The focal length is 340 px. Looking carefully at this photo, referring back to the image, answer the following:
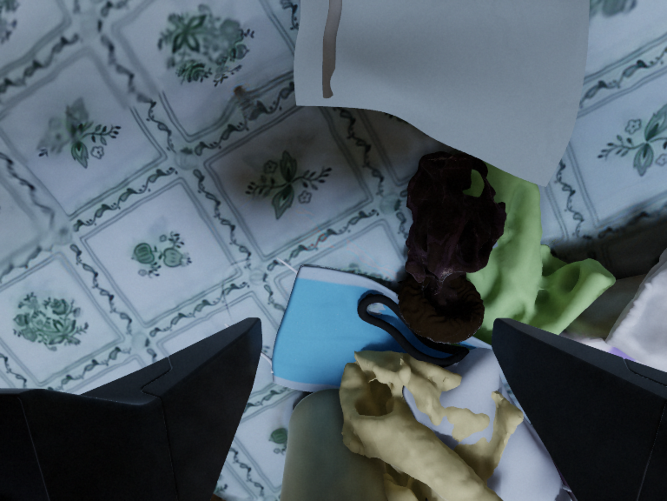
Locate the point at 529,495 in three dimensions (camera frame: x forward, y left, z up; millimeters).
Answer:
(220, -128, -160)

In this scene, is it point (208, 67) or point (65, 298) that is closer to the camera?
point (208, 67)

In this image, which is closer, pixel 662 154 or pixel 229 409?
pixel 229 409

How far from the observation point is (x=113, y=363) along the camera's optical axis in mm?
248

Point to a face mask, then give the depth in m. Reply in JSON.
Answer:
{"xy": [488, 379], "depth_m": 0.200}

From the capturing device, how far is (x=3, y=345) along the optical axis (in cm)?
24.5

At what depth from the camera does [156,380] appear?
0.063m

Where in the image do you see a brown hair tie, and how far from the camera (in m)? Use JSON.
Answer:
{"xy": [472, 321], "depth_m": 0.200}

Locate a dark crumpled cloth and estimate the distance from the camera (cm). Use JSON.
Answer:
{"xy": [441, 218], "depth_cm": 18.2}

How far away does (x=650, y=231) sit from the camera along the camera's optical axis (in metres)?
0.218

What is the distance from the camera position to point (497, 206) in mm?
191

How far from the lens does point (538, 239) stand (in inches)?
8.09

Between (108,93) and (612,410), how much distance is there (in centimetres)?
26.6

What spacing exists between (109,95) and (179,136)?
0.152ft

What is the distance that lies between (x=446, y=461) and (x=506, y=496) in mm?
77

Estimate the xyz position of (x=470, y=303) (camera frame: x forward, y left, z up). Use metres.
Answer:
(0.212, -0.086, -0.034)

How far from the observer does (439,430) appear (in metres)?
0.195

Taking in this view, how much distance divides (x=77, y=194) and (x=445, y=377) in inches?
10.25

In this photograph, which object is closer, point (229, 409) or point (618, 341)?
point (229, 409)

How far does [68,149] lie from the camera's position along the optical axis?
211mm

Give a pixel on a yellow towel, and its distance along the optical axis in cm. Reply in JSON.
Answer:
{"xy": [434, 477], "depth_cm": 17.8}
